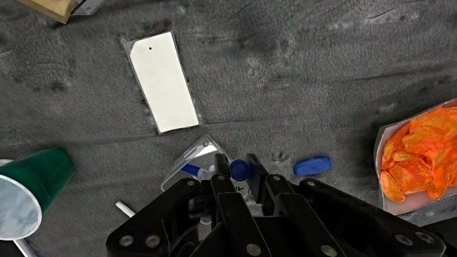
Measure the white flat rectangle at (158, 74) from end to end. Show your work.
True size ≈ 13.7 cm
Edges: (147, 36), (175, 128)
Size in pixels = sqrt((175 - 147)^2 + (128 - 36)^2) = 96 px
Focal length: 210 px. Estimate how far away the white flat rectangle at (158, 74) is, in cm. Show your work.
Depth = focal length * true size / size in pixels = 210 * 13.7 / 96 = 30.0 cm
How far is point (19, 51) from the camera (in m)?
0.300
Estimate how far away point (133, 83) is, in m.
0.324
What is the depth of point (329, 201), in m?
0.111
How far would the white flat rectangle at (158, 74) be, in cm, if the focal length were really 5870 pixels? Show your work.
Depth = focal length * true size / size in pixels = 5870 * 13.7 / 96 = 837.7 cm
